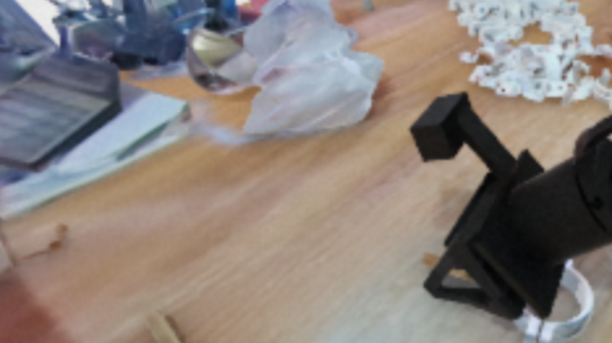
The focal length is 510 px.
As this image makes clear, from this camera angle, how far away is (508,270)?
27.4 centimetres

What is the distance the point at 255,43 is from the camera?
706mm

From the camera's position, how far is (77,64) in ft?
2.166

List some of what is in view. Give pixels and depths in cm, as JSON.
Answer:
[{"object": "dark grey calculator", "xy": [74, 87], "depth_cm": 63.1}]

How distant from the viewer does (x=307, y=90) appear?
1.831 feet

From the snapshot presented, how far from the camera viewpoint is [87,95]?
2.027 feet

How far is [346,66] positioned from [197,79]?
0.175 meters

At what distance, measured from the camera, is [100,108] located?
0.596m

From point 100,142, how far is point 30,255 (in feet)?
0.434

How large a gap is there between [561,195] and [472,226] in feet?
0.211

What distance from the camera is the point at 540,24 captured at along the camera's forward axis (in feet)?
2.378

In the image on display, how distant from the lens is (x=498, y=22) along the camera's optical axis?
72.9 cm

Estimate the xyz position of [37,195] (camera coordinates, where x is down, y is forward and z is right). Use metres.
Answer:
(0.022, 0.546, -0.230)

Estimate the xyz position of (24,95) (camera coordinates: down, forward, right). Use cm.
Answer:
(-7.8, 62.6, -27.4)
